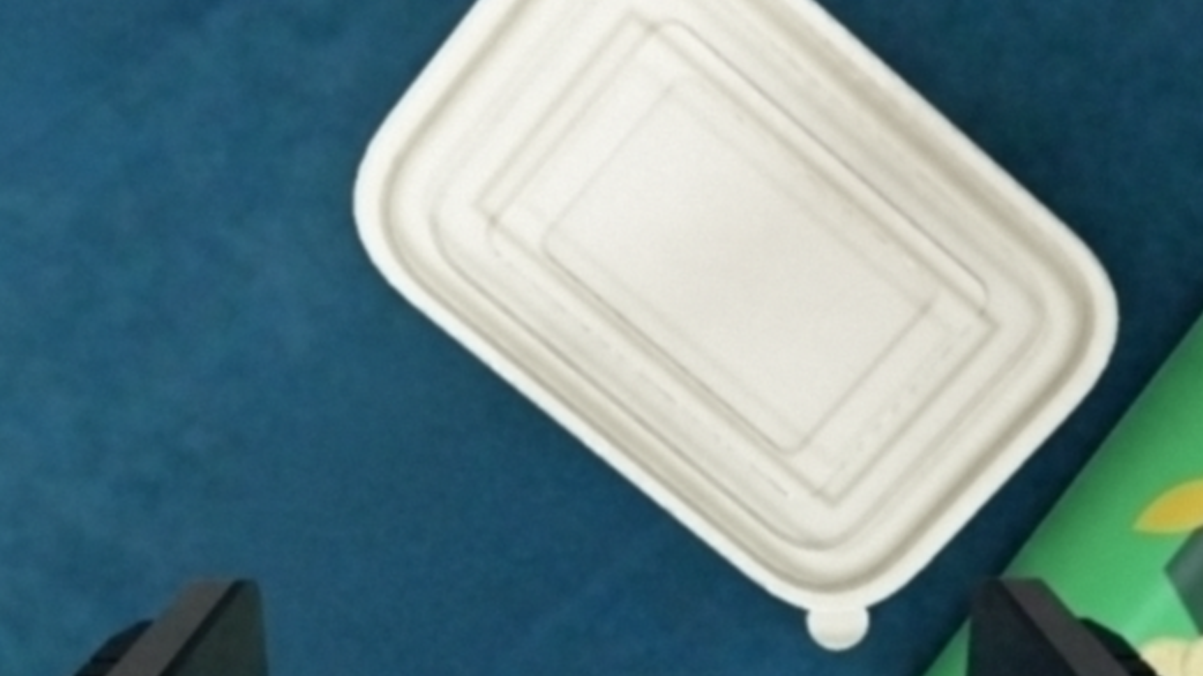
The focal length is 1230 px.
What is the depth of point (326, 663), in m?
0.399
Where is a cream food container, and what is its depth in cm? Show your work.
Location: (781, 250)
Opposite edges: (464, 18), (994, 492)
Span in the image = sqrt((994 - 464)^2 + (492 - 18)^2) = 711 px
Real span: about 18.5 cm
Depth = focal length * real span / span in the image = 1230 * 18.5 / 711 = 32.0 cm
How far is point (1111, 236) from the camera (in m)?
0.364
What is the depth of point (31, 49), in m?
0.350
